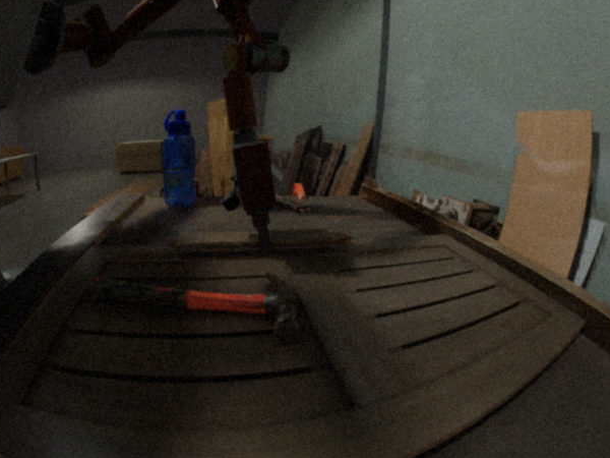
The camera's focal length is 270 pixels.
How much more remote from the camera is the blue water bottle at (176, 149) than the long wooden bar at (236, 239)?
(a) 6.8 cm
(b) 37.6 cm
(c) 21.3 cm
(d) 12.1 cm
c
How much more remote from the camera is the spot at (439, 256) than the spot at (141, 261)?
(a) 11.0 cm
(b) 21.4 cm
a
How much more remote from the camera is the spot at (267, 154) than the spot at (266, 357)?
(a) 5.5 cm
(b) 8.9 cm
b
How much more remote from the camera is the spot at (99, 264) than the spot at (545, 380)?
(a) 1.8 cm
(b) 3.6 cm
(c) 7.3 cm
(d) 14.7 cm
d
